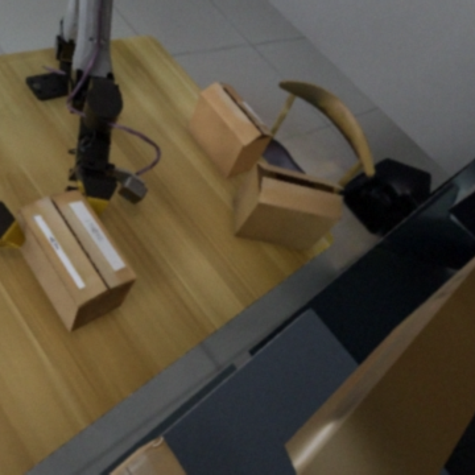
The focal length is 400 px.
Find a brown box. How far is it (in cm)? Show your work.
Position in the image: (95, 260)
Opposite edges: (39, 199), (108, 312)
Size in pixels = √((108 - 39)² + (312 - 199)²) = 132 px
True size ≈ 20.7 cm
Depth = focal length · true size / size in pixels = 400 · 20.7 / 132 = 62.7 cm
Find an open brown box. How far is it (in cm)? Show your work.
Position in the image: (280, 218)
Opposite edges: (233, 196), (341, 218)
Size in pixels = √((341 - 233)² + (218 - 196)²) = 110 px
True size ≈ 24.1 cm
Depth = focal length · true size / size in pixels = 400 · 24.1 / 110 = 87.6 cm
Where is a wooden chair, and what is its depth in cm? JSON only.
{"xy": [280, 158], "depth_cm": 155.8}
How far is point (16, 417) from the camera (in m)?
0.576
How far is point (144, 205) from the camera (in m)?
0.850
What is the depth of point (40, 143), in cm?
84.2
